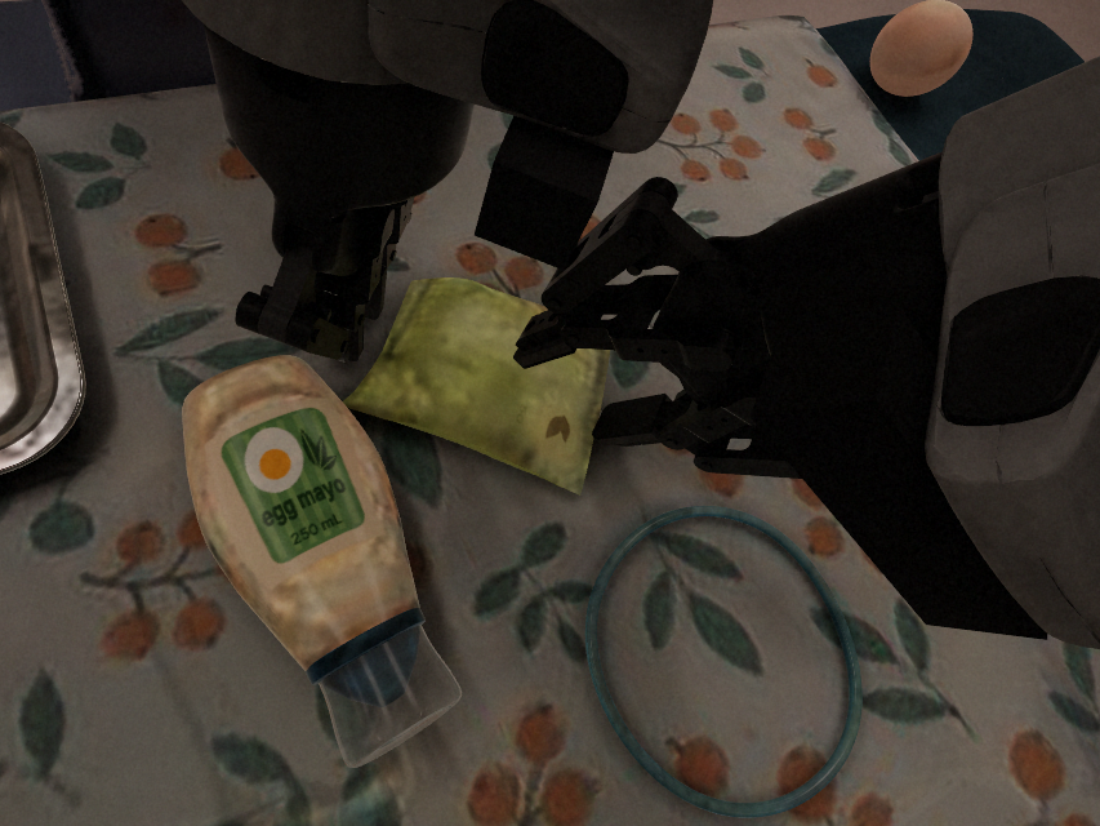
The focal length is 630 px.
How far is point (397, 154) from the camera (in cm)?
16.9
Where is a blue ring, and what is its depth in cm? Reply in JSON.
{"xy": [636, 750], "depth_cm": 25.9}
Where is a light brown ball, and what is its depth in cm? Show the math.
Position in the image: (929, 40)
Edges: (891, 18), (950, 77)
Apparent size = √((950 - 891)² + (77 - 18)²) = 83 px
True size ≈ 6.2 cm
Distance from the camera = focal length · true size / apparent size = 630 · 6.2 / 83 = 47.1 cm
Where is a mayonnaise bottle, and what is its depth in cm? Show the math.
Position in the image: (268, 496)
Edges: (218, 374), (428, 725)
Apparent size = √((428 - 218)² + (725 - 374)²) = 409 px
True size ≈ 15.3 cm
Distance from the camera = focal length · true size / apparent size = 630 · 15.3 / 409 = 23.6 cm
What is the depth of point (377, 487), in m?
0.250
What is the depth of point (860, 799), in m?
0.274
